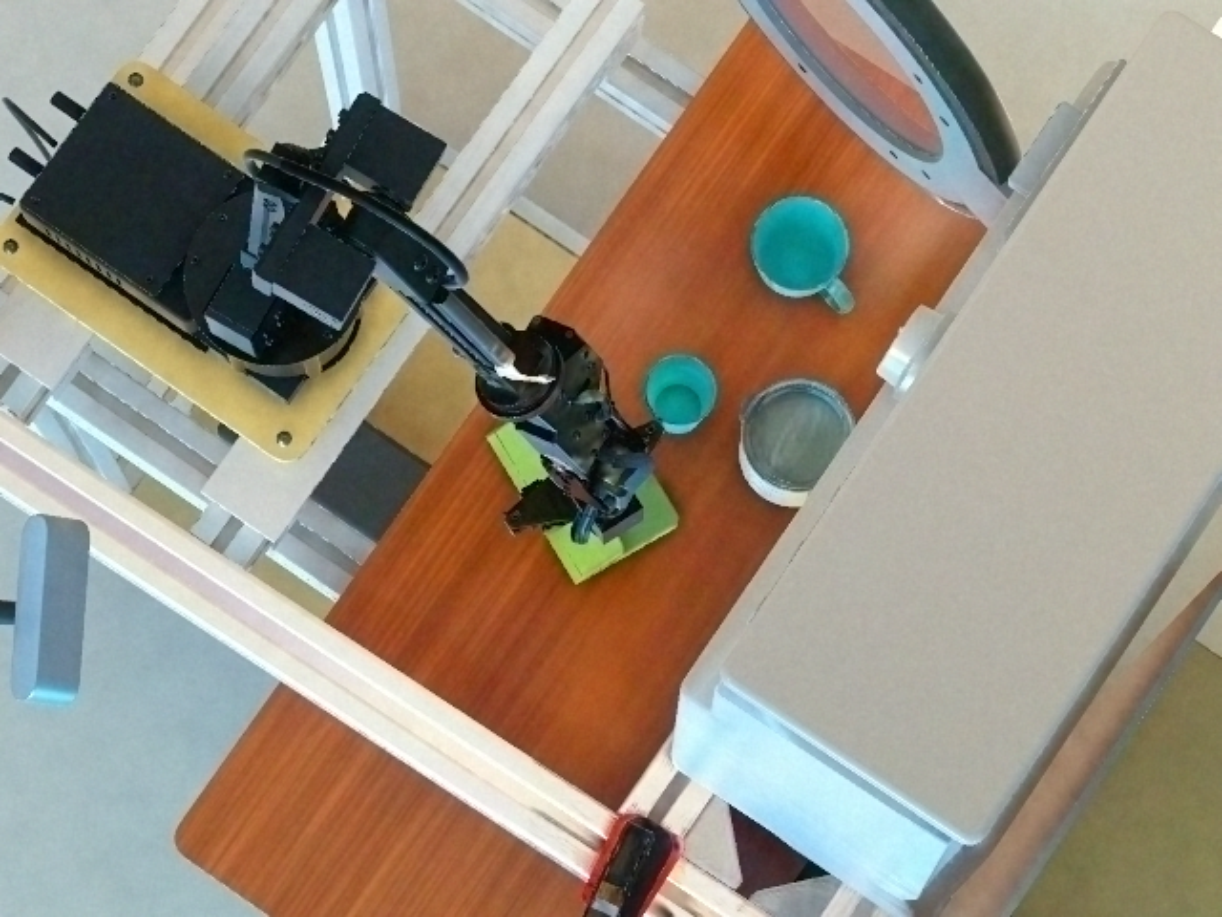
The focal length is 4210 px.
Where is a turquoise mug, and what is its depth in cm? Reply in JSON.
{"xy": [804, 260], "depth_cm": 245.1}
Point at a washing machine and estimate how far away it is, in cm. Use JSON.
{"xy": [1108, 323], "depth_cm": 194.9}
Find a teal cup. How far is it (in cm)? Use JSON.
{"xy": [690, 402], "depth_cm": 243.3}
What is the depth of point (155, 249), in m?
2.346
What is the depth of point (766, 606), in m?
1.925
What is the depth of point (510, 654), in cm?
240.8
